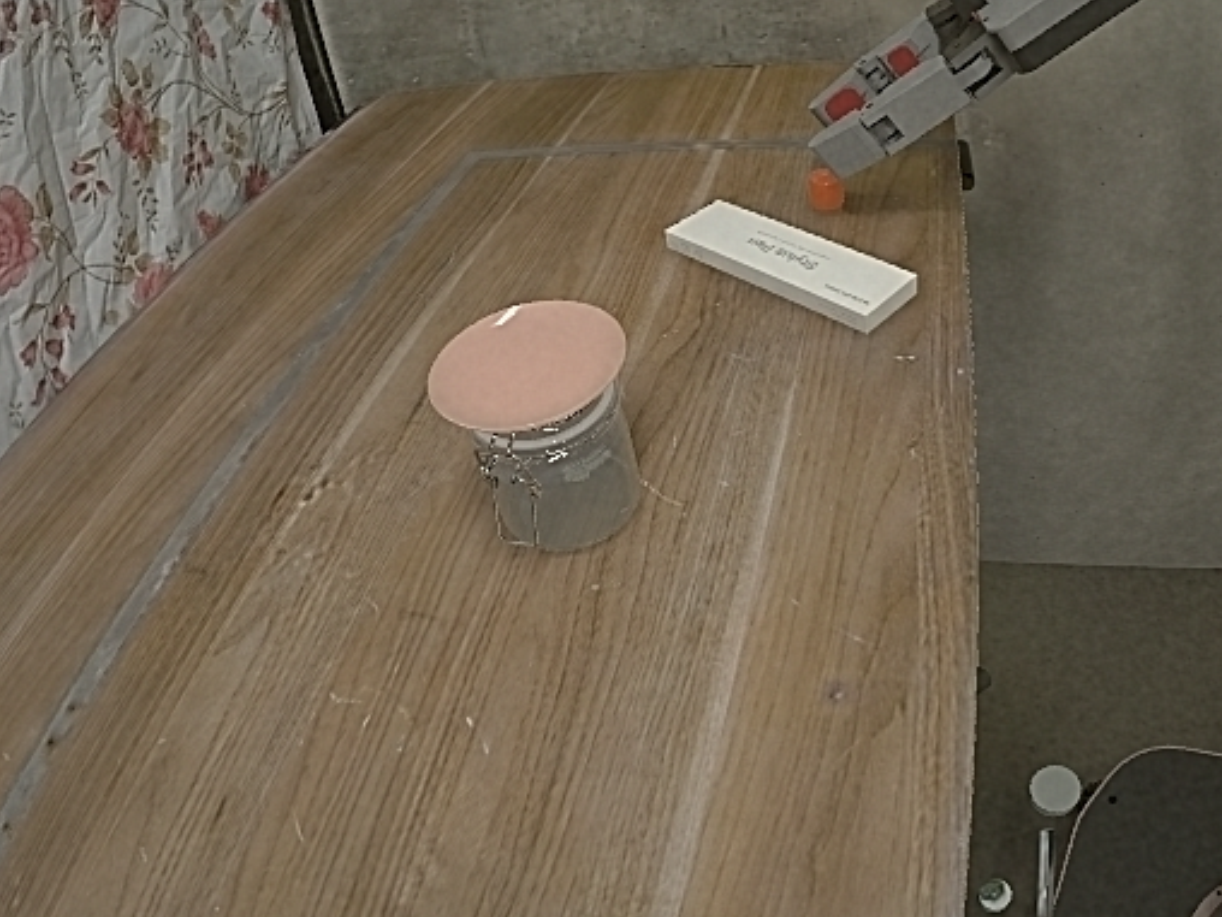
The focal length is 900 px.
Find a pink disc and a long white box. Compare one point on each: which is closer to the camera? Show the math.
Pink disc: at (520, 369), depth ≈ 43.4 cm
Long white box: at (819, 270), depth ≈ 60.8 cm
Depths: 43.4 < 60.8
Closer: pink disc
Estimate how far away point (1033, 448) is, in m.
1.271
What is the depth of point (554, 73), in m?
1.070
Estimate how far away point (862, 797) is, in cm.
33.1
